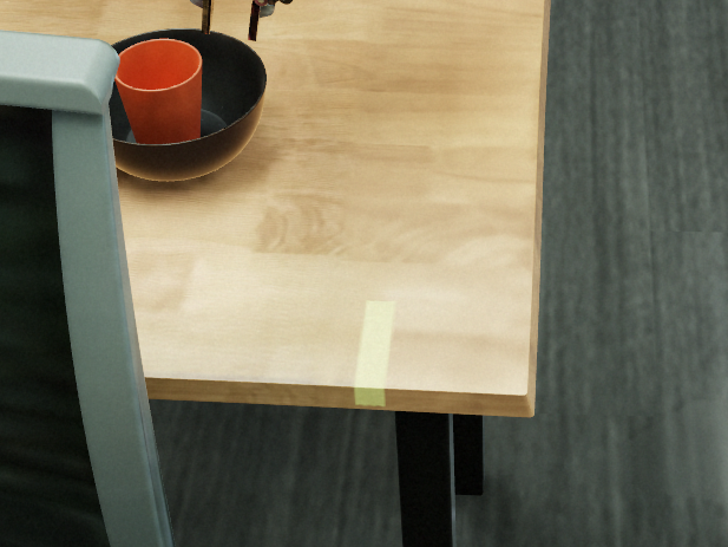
(1) Please report how much more distance separates the camera from point (417, 79) than from point (320, 321). (in feet)
Solution: Approx. 0.8 feet
(2) Need the closer of point (59, 441) and point (260, 169) to the camera.
Solution: Point (59, 441)
(3) Along the viewing direction, how far away is point (523, 147)? (in feet)
Solution: Approx. 5.0 feet
